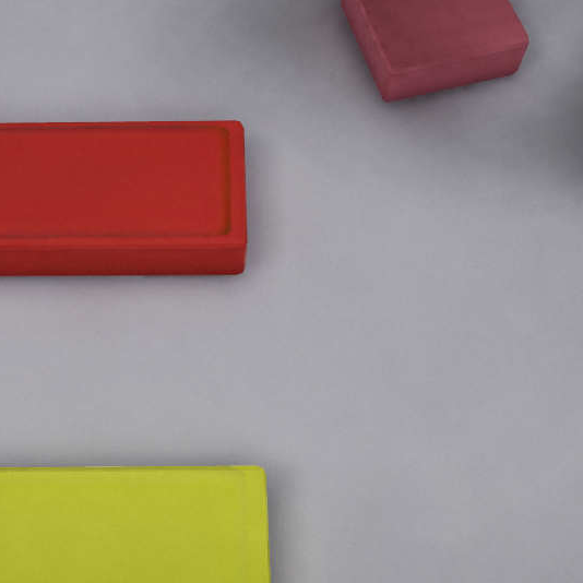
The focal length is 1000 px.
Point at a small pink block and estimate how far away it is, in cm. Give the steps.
Position in the image: (419, 1)
Edge pixels: (355, 38), (510, 4)
Apparent size = sqrt((510 - 355)**2 + (38 - 4)**2) = 159 px
Actual size ~ 3.3 cm
Depth = focal length * actual size / apparent size = 1000 * 3.3 / 159 = 20.8 cm
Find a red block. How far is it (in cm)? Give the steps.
Position in the image: (127, 168)
Edge pixels: (86, 122), (88, 276)
Apparent size = sqrt((88 - 86)**2 + (276 - 122)**2) = 154 px
Actual size ~ 3.2 cm
Depth = focal length * actual size / apparent size = 1000 * 3.2 / 154 = 20.8 cm
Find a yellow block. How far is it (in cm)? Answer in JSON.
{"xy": [156, 543], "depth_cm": 16.7}
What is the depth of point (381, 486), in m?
0.18
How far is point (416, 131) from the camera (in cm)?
21.8
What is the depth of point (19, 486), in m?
0.17
